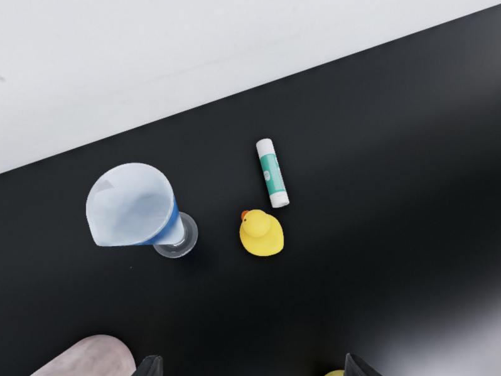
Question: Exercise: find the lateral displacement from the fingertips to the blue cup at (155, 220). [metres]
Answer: 0.085 metres left

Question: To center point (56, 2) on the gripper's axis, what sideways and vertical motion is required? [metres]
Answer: 0.134 metres left, 0.198 metres up

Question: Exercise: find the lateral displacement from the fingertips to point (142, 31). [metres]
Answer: 0.089 metres left

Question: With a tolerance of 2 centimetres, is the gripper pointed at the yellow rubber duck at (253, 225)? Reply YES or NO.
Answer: NO

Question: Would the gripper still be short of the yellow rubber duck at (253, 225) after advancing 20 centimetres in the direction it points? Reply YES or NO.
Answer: NO

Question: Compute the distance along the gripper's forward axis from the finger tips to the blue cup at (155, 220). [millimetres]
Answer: 140 millimetres

